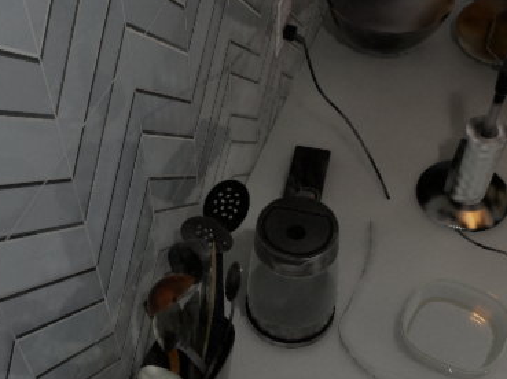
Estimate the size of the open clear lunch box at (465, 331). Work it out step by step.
Physical size: about 16.9 cm
Opposite edges: (405, 307), (505, 347)
Apparent size = sqrt((505 - 405)^2 + (347 - 307)^2) = 108 px
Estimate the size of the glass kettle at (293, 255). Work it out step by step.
Physical size: about 24.6 cm
Opposite edges: (290, 339), (297, 193)
Apparent size = sqrt((297 - 290)^2 + (339 - 193)^2) = 146 px
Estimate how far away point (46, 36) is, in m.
0.61
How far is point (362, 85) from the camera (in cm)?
162.6
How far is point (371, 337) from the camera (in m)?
1.27
